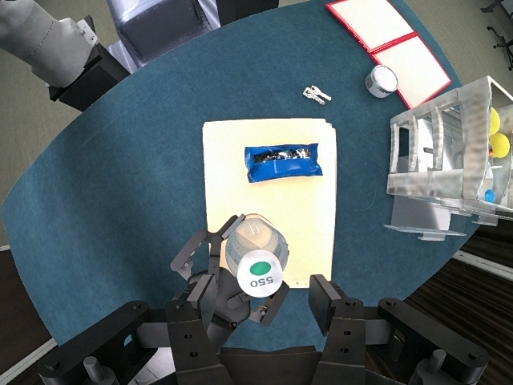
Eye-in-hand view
| the small silver keys L/R of the gripper | Right |
| left-right and up-down from the gripper axis to the blue packet at (263, 168) | Right: 0.7 centimeters; up: 9.5 centimeters |
| in-plane offset from the gripper's centerline to the yellow ball at (502, 147) | Right: 31.4 centimeters; up: 11.8 centimeters |
| horizontal and vertical TCP correction for the point at (244, 197) | Left: 2.3 centimeters; up: 4.7 centimeters |
| the point at (335, 171) offset left or right of the gripper | Right: 13.5 centimeters |
| gap fingertips the point at (414, 134) | 34.7 centimeters |
| Wrist camera up/down from the tool axis toward the small silver keys | Up |
| the yellow ball at (502, 147) distance along gripper axis | 3.5 centimeters |
